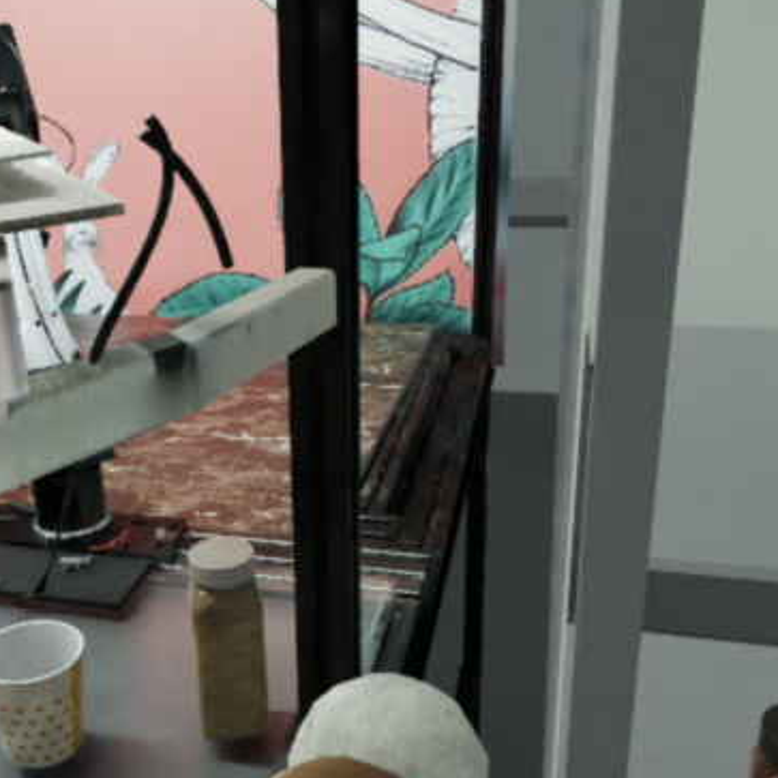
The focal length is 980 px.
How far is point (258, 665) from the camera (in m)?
0.59
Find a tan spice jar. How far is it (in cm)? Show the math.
Pixel: (217, 637)
Endpoints: (219, 538), (237, 737)
Size in pixels = √((237 - 219)² + (737 - 538)²) = 200 px
Real size ≈ 12.6 cm
Distance from the camera = focal length × real size / size in pixels = 980 × 12.6 / 200 = 61.7 cm
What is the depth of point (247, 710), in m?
0.60
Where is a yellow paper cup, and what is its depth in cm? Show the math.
Pixel: (48, 723)
Endpoints: (28, 621), (28, 766)
Size in pixels = 766 - 621 = 145 px
Real size ≈ 8.8 cm
Distance from the camera = focal length × real size / size in pixels = 980 × 8.8 / 145 = 59.5 cm
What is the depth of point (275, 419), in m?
1.14
